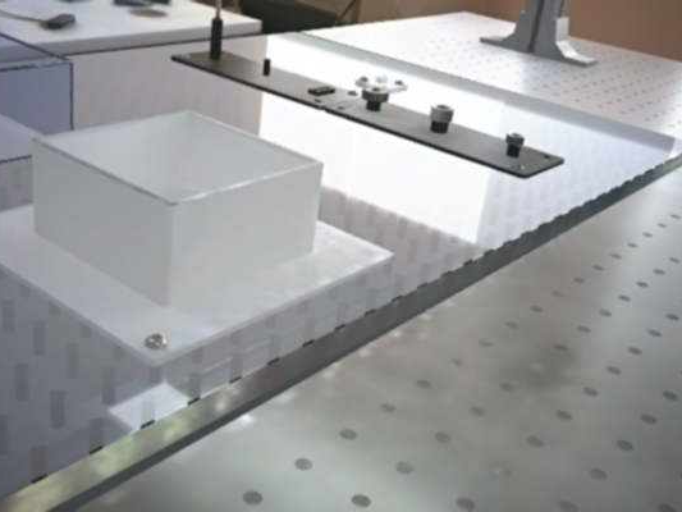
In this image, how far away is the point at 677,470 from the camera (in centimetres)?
32.2

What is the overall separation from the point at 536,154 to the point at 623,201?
12.7cm

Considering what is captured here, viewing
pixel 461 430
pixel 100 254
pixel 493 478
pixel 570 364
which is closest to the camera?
pixel 493 478

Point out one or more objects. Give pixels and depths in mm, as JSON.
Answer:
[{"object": "white square box", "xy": [175, 236], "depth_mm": 389}, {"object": "black plate", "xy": [494, 154], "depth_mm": 690}]

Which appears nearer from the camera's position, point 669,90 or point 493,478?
point 493,478

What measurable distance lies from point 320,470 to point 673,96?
84.1cm

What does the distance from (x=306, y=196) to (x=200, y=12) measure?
107.2cm

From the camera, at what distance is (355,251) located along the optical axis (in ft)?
1.597

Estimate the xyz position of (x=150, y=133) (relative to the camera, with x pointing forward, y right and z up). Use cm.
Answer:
(49.5, -10.9, 7.0)

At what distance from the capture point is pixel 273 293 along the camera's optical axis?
429 millimetres

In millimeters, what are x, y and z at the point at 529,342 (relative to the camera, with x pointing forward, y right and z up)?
(396, 85, -39)

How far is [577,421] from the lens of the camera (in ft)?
1.123

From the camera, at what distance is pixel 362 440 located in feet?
1.027

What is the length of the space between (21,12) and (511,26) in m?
0.730

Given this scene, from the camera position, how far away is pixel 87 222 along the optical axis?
423 mm

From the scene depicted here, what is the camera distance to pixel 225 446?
0.985 ft

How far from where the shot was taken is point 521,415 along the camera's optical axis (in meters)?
0.341
